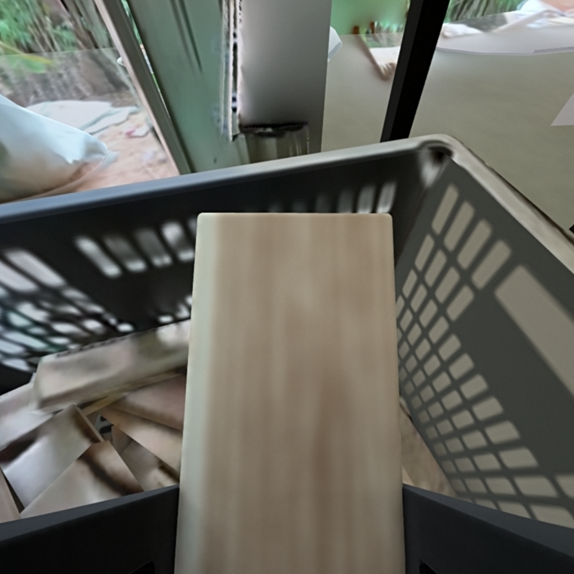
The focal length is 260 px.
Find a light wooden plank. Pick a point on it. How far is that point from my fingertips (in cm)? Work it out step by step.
Where the fingertips would meet: pixel (292, 513), depth ≈ 6.0 cm
Light wooden plank: pixel (263, 409), depth ≈ 5.6 cm
Ahead = object depth - fingertip depth = 5.6 - 6.0 = -0.4 cm
Right of the fingertips ≈ -0.6 cm
Down from the fingertips ≈ -2.7 cm
Distance = sqrt(ahead^2 + right^2 + down^2) = sqrt((-0.4)^2 + (-0.6)^2 + (-2.7)^2) = 2.8 cm
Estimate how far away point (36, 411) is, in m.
0.209
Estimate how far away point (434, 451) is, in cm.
31.3
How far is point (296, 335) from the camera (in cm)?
5.8
